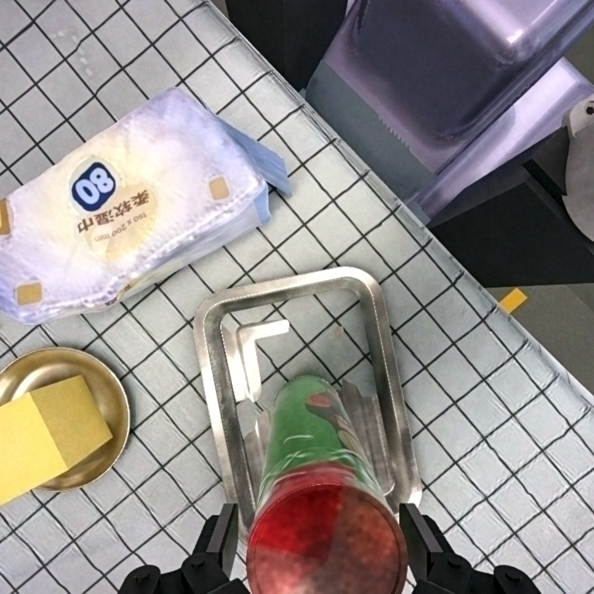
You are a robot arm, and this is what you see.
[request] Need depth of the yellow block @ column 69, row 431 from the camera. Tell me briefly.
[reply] Roughly 296 millimetres.
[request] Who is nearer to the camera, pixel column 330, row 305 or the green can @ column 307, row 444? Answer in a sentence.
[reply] I'd say the green can @ column 307, row 444.
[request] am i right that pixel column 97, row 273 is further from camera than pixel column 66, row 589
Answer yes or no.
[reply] no
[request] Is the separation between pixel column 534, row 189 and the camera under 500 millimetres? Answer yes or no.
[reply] yes
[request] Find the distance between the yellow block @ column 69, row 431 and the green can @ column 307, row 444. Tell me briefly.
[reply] roughly 228 millimetres
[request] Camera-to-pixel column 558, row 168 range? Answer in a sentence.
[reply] It's roughly 340 millimetres from the lens.
